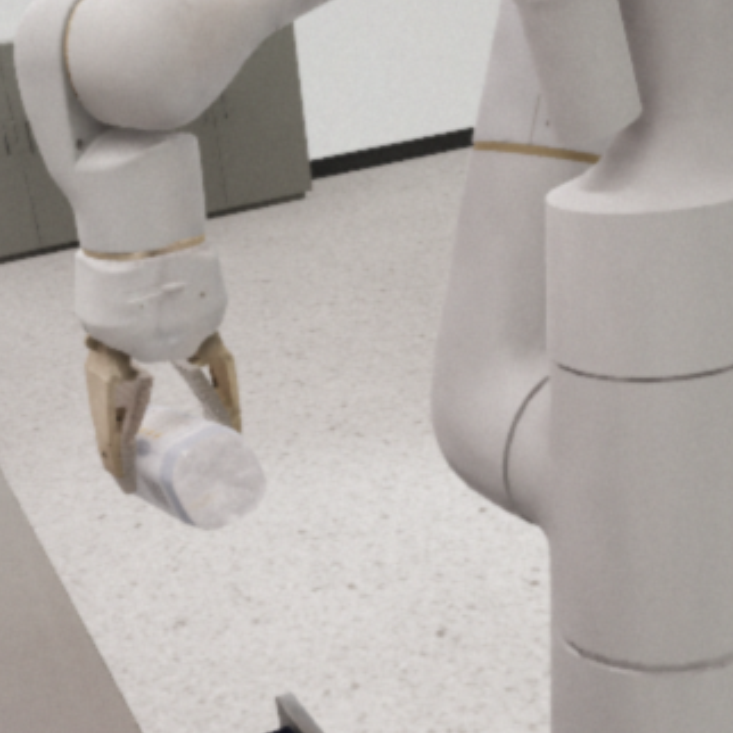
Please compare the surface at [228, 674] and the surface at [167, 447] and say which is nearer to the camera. surface at [167, 447]
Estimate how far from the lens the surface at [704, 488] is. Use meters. 0.73
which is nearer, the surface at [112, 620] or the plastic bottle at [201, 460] plastic bottle at [201, 460]
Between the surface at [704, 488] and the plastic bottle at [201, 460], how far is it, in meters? 0.33
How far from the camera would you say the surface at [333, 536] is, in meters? 2.35
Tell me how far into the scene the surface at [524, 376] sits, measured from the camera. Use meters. 0.85
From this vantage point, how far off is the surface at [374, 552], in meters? 2.27
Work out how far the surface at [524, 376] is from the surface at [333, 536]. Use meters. 1.55
